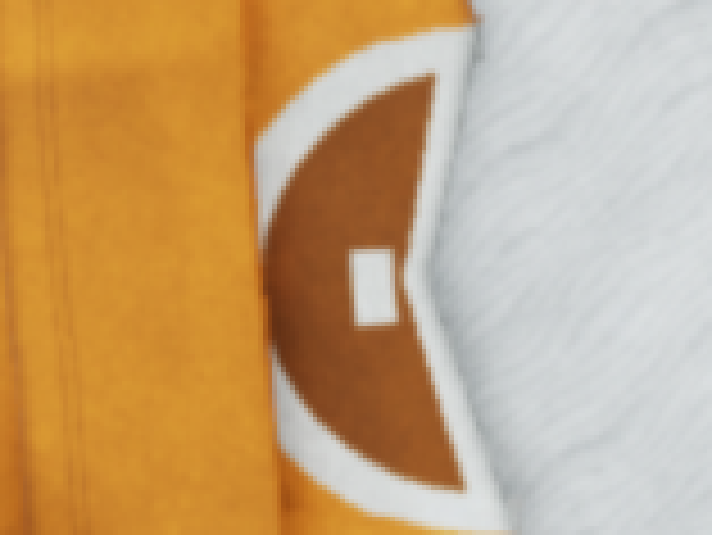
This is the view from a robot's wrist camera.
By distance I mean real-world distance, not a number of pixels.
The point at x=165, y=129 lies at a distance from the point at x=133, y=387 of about 8 centimeters.
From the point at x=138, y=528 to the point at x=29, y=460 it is 4 centimeters.
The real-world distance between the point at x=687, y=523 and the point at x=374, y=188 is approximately 14 centimeters.
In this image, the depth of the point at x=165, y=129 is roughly 30 centimeters.
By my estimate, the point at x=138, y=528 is 28 centimeters from the camera.
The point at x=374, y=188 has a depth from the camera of 30 centimeters.
